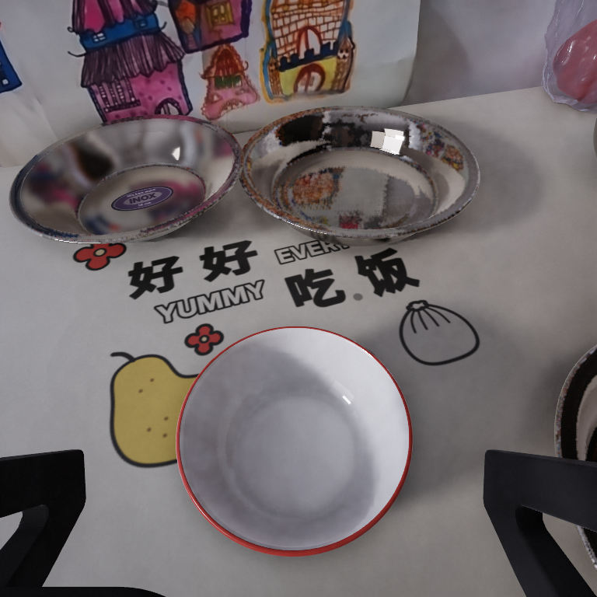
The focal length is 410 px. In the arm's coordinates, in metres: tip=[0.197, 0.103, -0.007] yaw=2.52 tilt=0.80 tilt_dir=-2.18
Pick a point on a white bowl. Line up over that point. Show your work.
White bowl: at (321, 431)
Going straight down, the gripper lands at: (291, 530)
Gap right in the picture ~ 0.013 m
Gap up in the picture ~ 0.039 m
Picture right, in the arm's axes = (cos(yaw), sin(yaw)) = (cos(2.52), sin(2.52)) = (-0.813, 0.582)
Picture up, in the arm's axes = (-sin(yaw), cos(yaw)) = (-0.582, -0.813)
Move = gap right * picture right + gap up * picture up = 0.013 * (-0.813, 0.582) + 0.039 * (-0.582, -0.813) = (-0.033, -0.024) m
Goal = tip + move = (0.197, 0.103) + (-0.033, -0.024) = (0.164, 0.079) m
Distance to move = sqrt((-0.033)**2 + (-0.024)**2) = 0.041 m
Lined up before the move (within 0.02 m)? 0.041 >= 0.02, so no
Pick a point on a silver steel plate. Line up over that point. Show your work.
Silver steel plate: at (54, 193)
Going straight down, the gripper lands at: (291, 530)
Gap right in the picture ~ -0.163 m
Gap up in the picture ~ 0.203 m
Picture right, in the arm's axes = (cos(yaw), sin(yaw)) = (cos(2.52), sin(2.52)) = (-0.813, 0.582)
Picture up, in the arm's axes = (-sin(yaw), cos(yaw)) = (-0.582, -0.813)
Move = gap right * picture right + gap up * picture up = -0.163 * (-0.813, 0.582) + 0.203 * (-0.582, -0.813) = (0.014, -0.260) m
Goal = tip + move = (0.197, 0.103) + (0.014, -0.260) = (0.211, -0.157) m
Distance to move = sqrt(0.014**2 + (-0.260)**2) = 0.260 m
Lined up before the move (within 0.02 m)? 0.260 >= 0.02, so no
